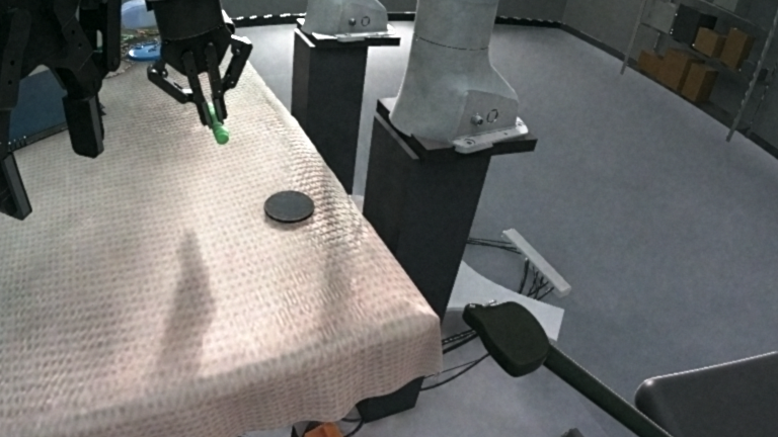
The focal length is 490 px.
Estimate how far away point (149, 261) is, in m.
0.457
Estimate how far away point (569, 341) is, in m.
1.434
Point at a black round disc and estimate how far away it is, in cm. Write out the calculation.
Location: (289, 208)
Edges: (263, 206), (315, 206)
Apparent span = 315 - 263 = 52 px
Actual span ≈ 5.9 cm
Depth = focal length · actual span / apparent span = 490 · 5.9 / 52 = 55.6 cm
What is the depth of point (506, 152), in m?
0.727
